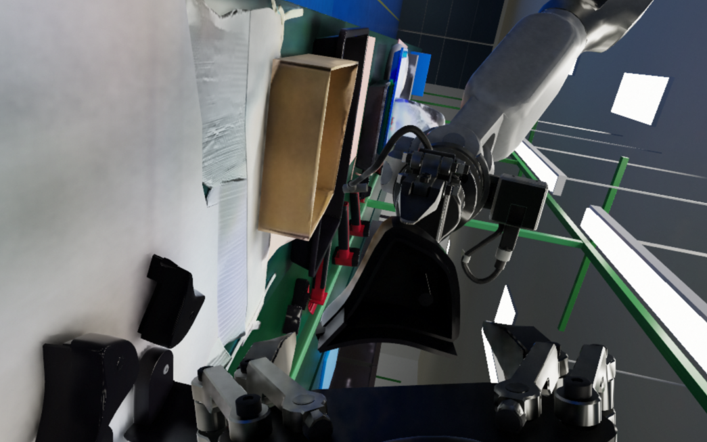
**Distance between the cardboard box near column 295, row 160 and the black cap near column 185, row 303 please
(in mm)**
284 millimeters

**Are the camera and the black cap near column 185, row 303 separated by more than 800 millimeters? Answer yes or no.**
No

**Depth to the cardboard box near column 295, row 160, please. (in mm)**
620 millimeters

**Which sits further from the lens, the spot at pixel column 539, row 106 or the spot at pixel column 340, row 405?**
The spot at pixel column 539, row 106

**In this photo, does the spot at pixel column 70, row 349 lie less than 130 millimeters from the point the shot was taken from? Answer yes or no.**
No

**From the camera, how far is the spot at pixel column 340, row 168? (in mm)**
1141 millimeters

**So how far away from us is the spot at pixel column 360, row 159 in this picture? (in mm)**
1805 millimeters

